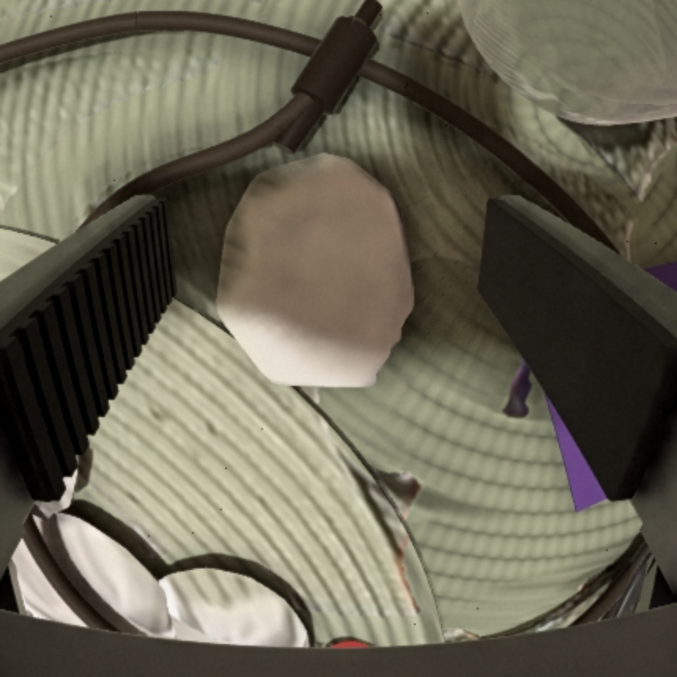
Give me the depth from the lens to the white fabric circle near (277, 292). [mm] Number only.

121

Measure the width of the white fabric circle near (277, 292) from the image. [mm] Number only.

45

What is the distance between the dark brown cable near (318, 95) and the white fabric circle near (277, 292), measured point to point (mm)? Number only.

47

